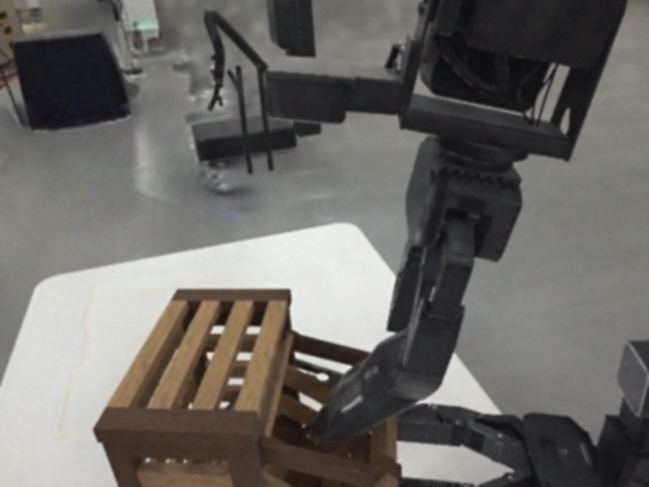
The slatted wooden structure seen at (207, 419) — depth (mm)? Answer in a sentence.
Answer:
The depth is 354 millimeters.
How far does the spot at pixel (31, 459) lie from the point of view of this shot (mm)? Tell me briefly.
Answer:
622 millimeters or so.
Is the spot at pixel (41, 344) more distant from the camera than 2000 millimeters?
Answer:
no
Figure out the depth difference between the spot at pixel (302, 237) and the closer spot at pixel (429, 334)
In mm, please. Tell me briefly.
Answer:
Roughly 737 millimeters.
Relative to the camera, is the spot at pixel (69, 464) nearer than the spot at pixel (436, 221)?
Answer:
no
How far is the spot at pixel (340, 104) from me, looking through this camera (mm)? Answer in a sentence.
Answer:
It's about 295 millimeters away.
What's the straight distance from the slatted wooden structure seen at (207, 419) over to the spot at pixel (302, 237) (mm)? Tell me briefly.
Answer:
Close to 716 millimeters.
